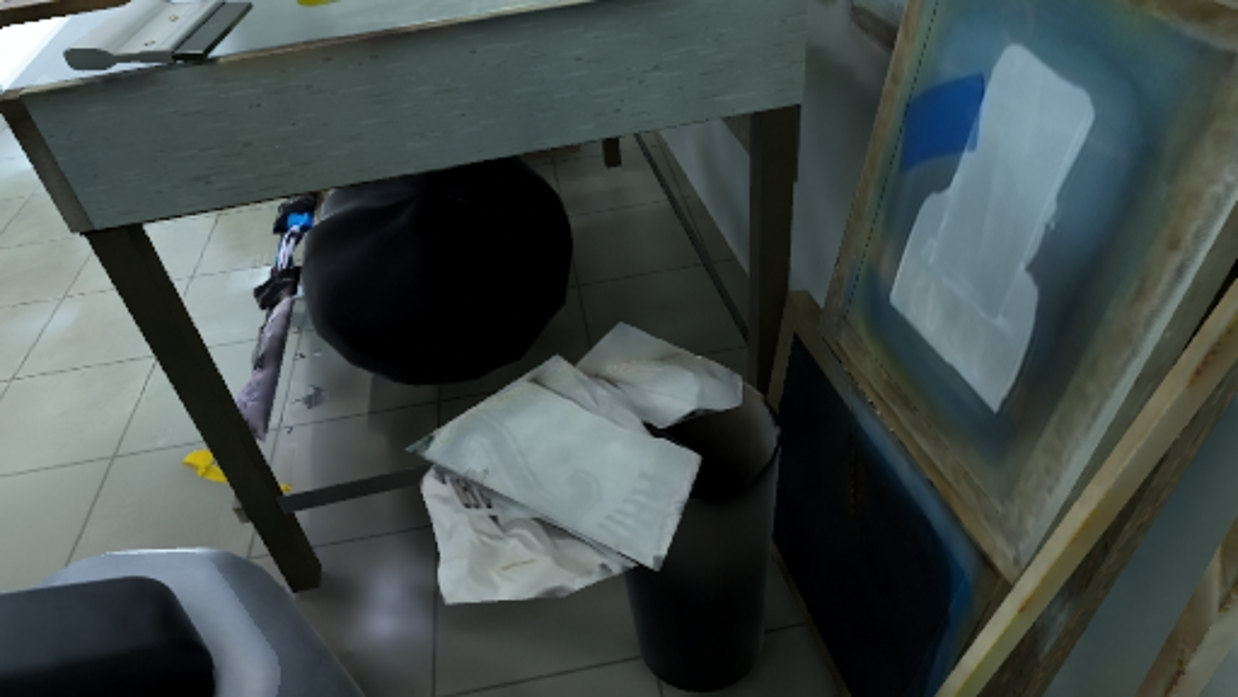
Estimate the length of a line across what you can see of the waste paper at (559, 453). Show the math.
True span ≈ 14.8 cm
Endpoints: (534, 507), (593, 382)
Span in the image = √((593 − 534)² + (507 − 382)²) = 138 px
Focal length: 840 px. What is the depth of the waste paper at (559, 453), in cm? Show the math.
Depth = focal length × true span ÷ span in the image = 840 × 14.8 ÷ 138 = 90.1 cm
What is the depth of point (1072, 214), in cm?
60.9
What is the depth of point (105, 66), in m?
0.793
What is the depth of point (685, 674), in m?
1.079
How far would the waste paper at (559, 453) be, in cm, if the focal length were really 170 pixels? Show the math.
Depth = focal length × true span ÷ span in the image = 170 × 14.8 ÷ 138 = 18.2 cm
